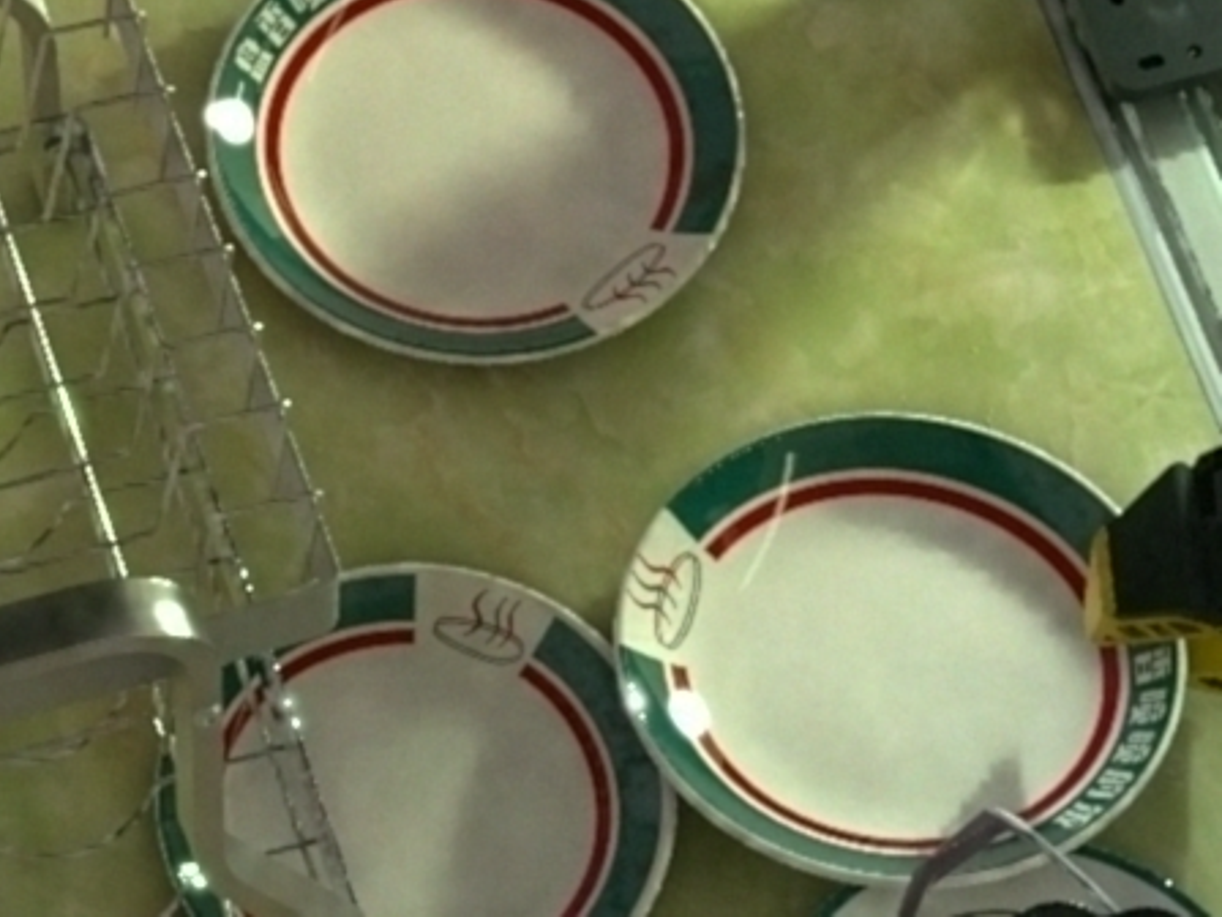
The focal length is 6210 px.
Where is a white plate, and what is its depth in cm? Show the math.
Location: (473, 118)
Opposite edges: (207, 133), (744, 133)
Size in the image = 744 - 207 = 537 px
Actual size ≈ 19.9 cm
Distance = focal length · actual size / size in the image = 6210 · 19.9 / 537 = 230.1 cm
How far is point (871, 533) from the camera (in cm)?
223.4
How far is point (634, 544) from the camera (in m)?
2.237
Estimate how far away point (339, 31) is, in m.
2.343
